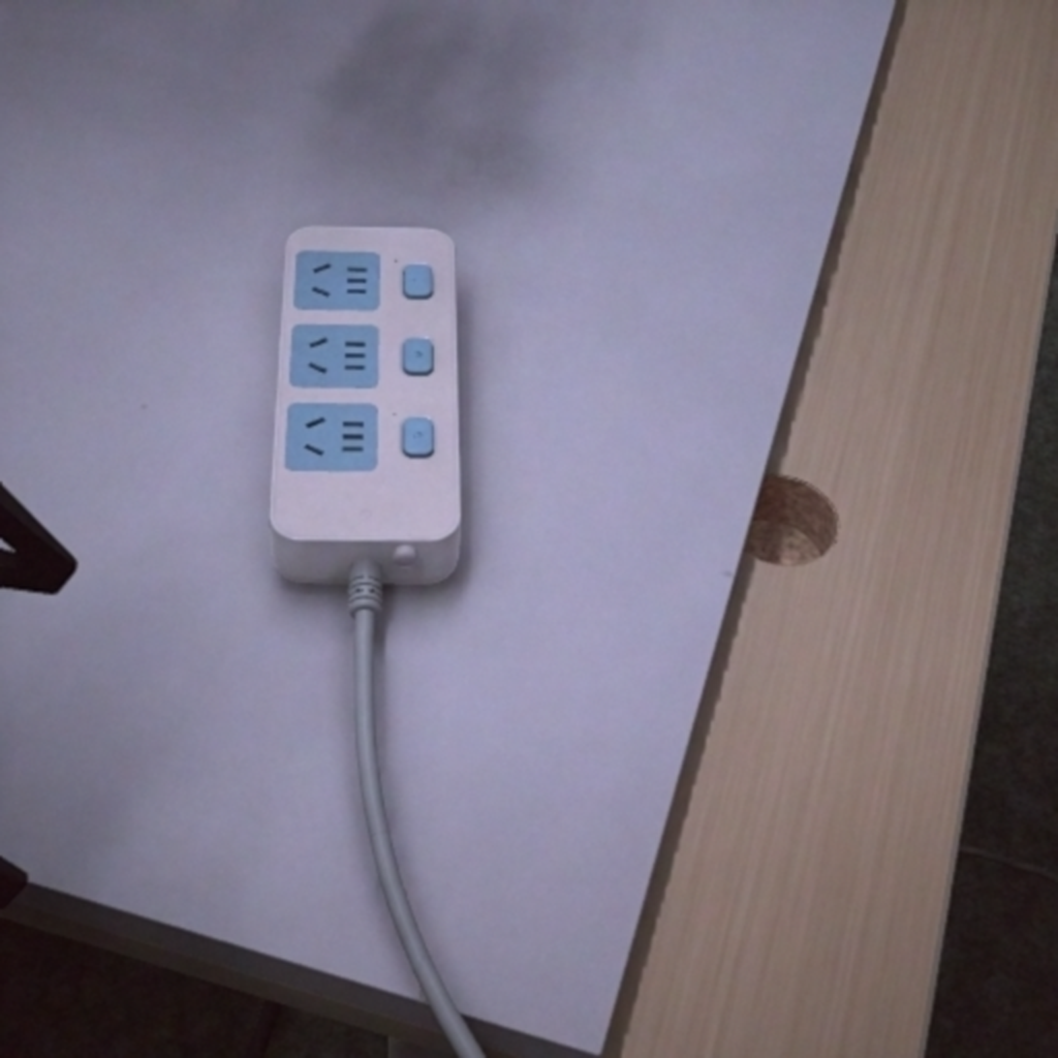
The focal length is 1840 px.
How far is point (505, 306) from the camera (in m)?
0.780
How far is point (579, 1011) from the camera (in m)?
0.586
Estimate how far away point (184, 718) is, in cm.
64.4
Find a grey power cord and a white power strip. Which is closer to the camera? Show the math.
Grey power cord: pixel (443, 1003), depth ≈ 57.6 cm
White power strip: pixel (356, 284), depth ≈ 74.2 cm
Comparison: 57.6 < 74.2
Answer: grey power cord
